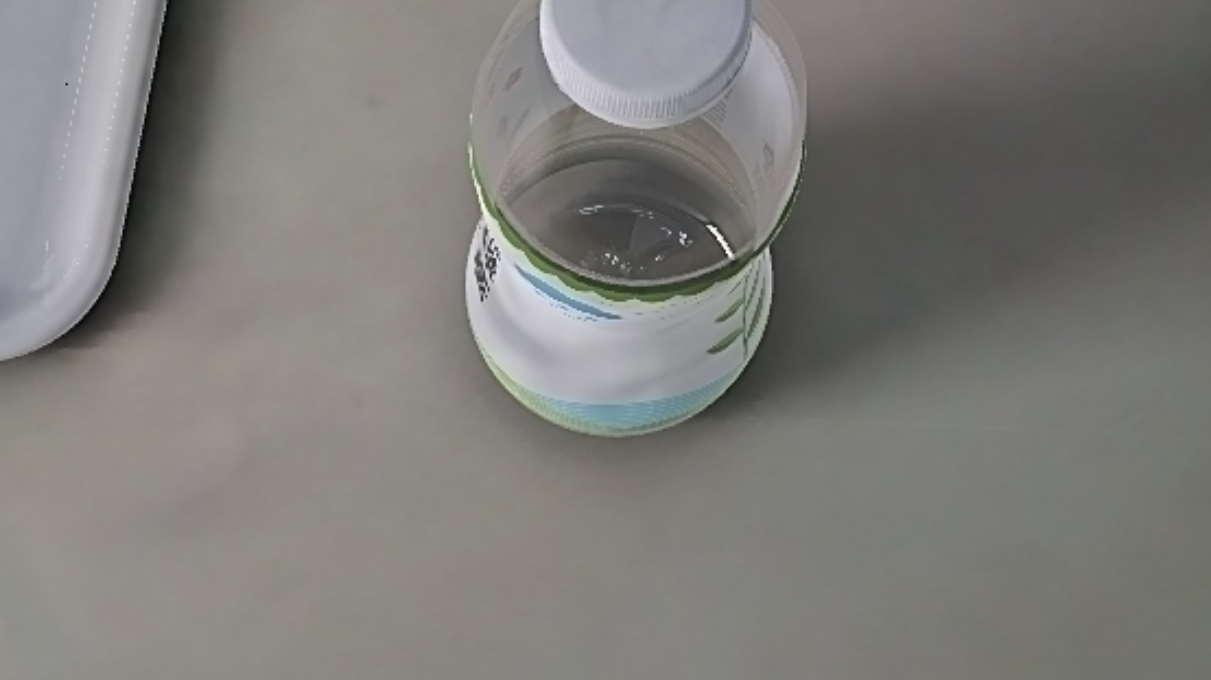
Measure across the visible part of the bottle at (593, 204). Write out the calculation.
True size ≈ 6.4 cm
Endpoints: (479, 198), (789, 215)
Size in the image = √((789 - 479)² + (215 - 198)²) = 310 px
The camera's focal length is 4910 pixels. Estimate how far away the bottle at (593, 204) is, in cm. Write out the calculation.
Depth = focal length · true size / size in the image = 4910 · 6.4 / 310 = 101.4 cm
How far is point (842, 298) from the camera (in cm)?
114.6
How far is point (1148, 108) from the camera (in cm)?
115.8
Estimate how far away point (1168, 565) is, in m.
1.125
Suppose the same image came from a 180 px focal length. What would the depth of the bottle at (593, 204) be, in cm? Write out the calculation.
Depth = focal length · true size / size in the image = 180 · 6.4 / 310 = 3.7 cm
